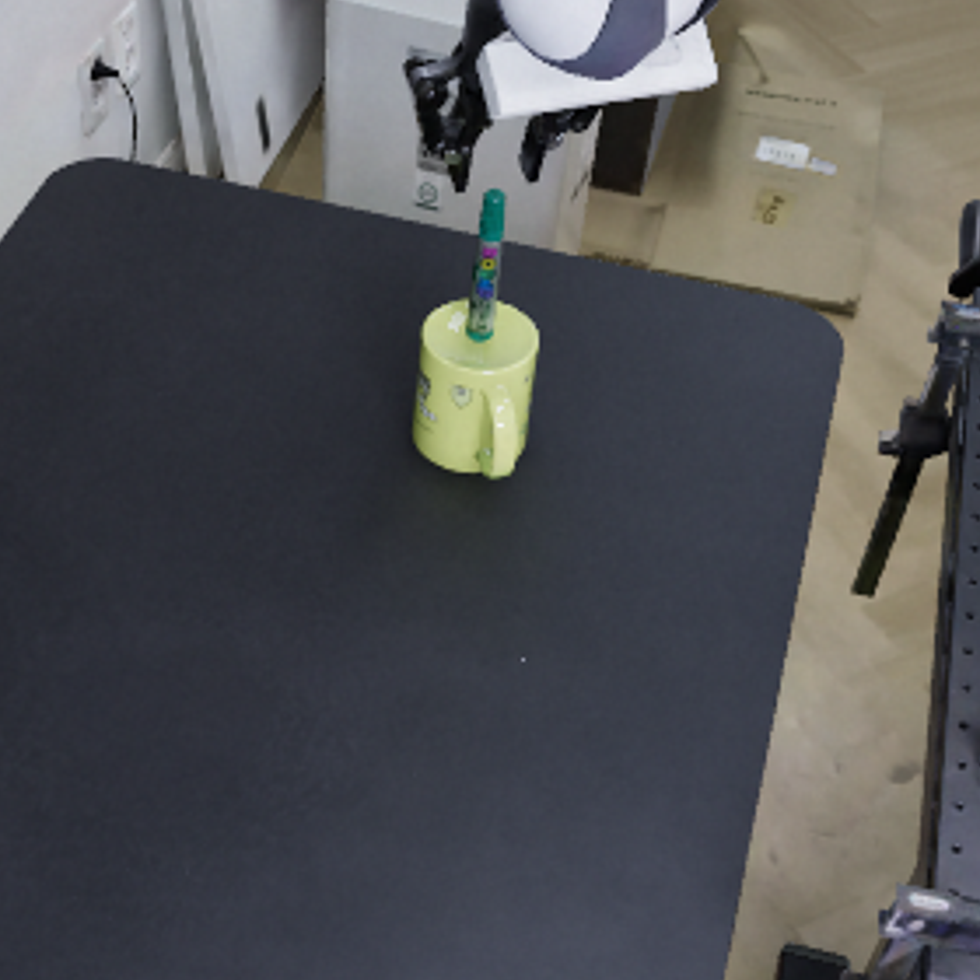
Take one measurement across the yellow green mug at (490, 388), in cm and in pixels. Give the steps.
True size ≈ 8.3 cm
Opposite edges: (416, 379), (531, 394)
Size in the image = √((531 − 416)² + (394 − 379)²) = 116 px
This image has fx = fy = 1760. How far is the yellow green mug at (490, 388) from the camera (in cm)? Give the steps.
Distance = focal length × true size / size in the image = 1760 × 8.3 / 116 = 125.9 cm
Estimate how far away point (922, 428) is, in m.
1.296
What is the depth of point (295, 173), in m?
2.822
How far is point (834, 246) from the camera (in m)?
2.758
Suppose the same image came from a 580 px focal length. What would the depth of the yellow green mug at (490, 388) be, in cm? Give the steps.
Distance = focal length × true size / size in the image = 580 × 8.3 / 116 = 41.5 cm
